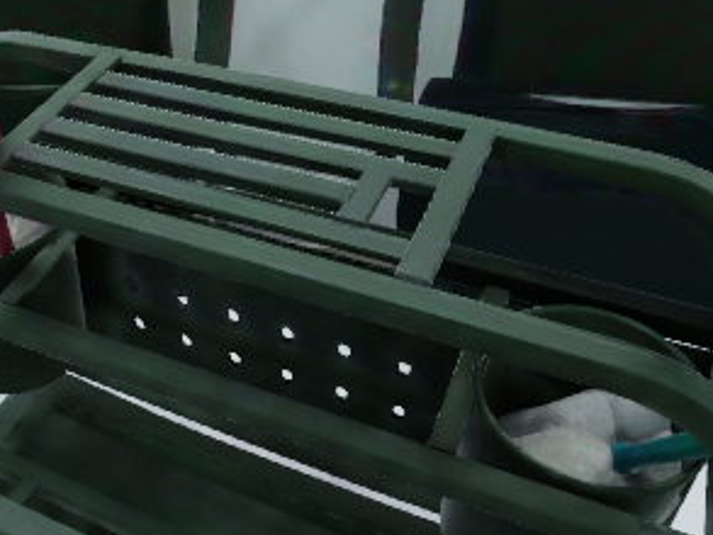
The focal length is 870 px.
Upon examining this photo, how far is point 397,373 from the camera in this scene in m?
0.390

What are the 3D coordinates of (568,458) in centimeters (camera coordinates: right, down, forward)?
(6.6, 6.2, 30.2)

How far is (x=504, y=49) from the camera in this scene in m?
1.209

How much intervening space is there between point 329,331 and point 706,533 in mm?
164

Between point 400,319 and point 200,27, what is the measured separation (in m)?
0.805

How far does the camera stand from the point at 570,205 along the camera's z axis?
1138 millimetres

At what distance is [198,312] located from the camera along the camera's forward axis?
411 millimetres

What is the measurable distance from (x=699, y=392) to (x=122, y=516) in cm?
25.5

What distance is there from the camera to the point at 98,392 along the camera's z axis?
508 millimetres

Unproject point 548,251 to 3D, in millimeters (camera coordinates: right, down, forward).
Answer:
(215, -19, 1070)

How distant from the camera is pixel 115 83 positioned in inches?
12.54

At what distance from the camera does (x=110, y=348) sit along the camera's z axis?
0.310 meters

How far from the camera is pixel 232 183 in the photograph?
0.277 m

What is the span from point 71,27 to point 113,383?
0.851 meters

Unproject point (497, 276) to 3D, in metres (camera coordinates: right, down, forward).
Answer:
(0.050, 0.003, 0.340)

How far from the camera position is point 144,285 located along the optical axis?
0.414 meters
